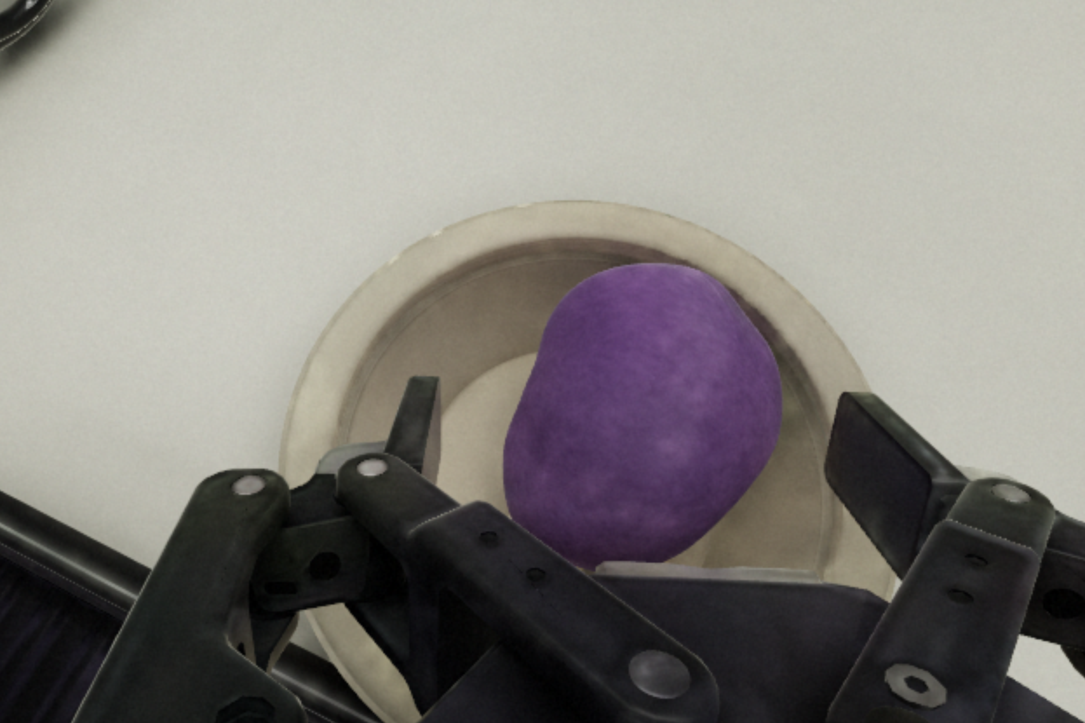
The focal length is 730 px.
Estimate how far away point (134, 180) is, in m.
0.274
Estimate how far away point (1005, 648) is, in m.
0.077
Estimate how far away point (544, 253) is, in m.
0.225
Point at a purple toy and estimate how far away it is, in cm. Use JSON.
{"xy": [634, 351], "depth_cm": 16.2}
